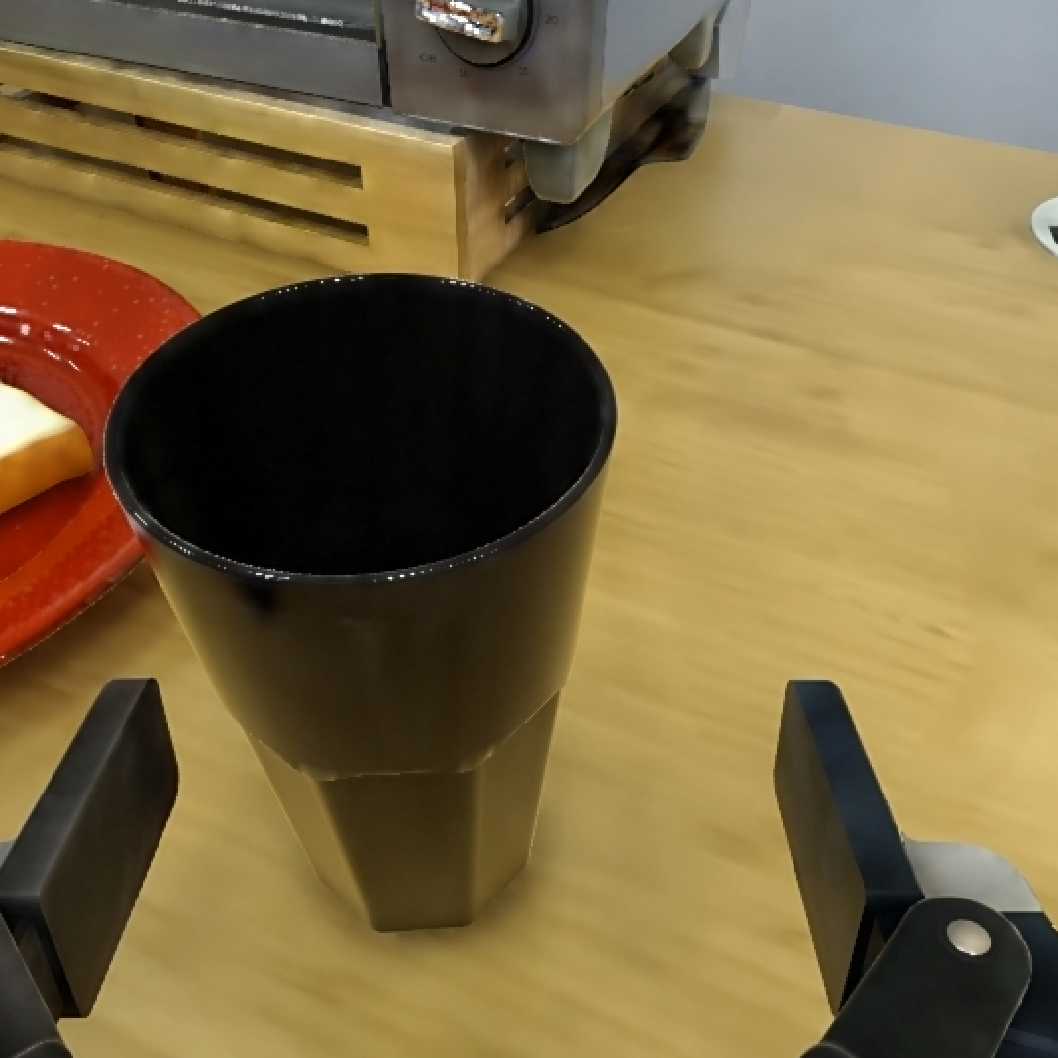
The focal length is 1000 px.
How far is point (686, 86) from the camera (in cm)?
59.3
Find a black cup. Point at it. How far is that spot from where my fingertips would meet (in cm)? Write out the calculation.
Where the fingertips would meet: pixel (479, 675), depth ≈ 15.2 cm
Black cup: pixel (385, 694), depth ≈ 14.4 cm
Ahead = object depth - fingertip depth = 14.4 - 15.2 = -0.8 cm
Right of the fingertips ≈ -1.3 cm
Down from the fingertips ≈ 0.2 cm
Straight-line distance = √(ahead² + right² + down²) = √((-0.8)² + (-1.3)² + 0.2²) = 1.5 cm
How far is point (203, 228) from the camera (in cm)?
45.6
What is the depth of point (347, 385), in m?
0.191
